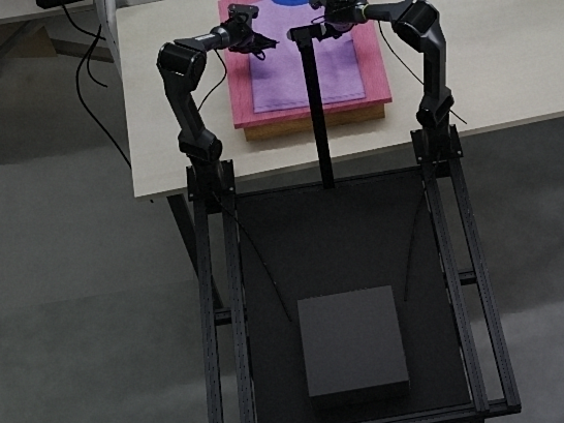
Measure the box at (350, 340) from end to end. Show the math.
Real size ≈ 26.9 cm
Endpoints: (342, 291), (361, 402)
Size in the image = √((361 - 342)² + (402 - 291)²) = 113 px
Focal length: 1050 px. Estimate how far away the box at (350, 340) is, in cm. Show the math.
Distance = focal length · real size / size in the image = 1050 · 26.9 / 113 = 250.0 cm
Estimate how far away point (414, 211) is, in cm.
268.8
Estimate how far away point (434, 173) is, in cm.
270.1
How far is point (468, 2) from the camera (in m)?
3.095
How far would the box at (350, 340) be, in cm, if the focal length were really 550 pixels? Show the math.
Distance = focal length · real size / size in the image = 550 · 26.9 / 113 = 130.9 cm
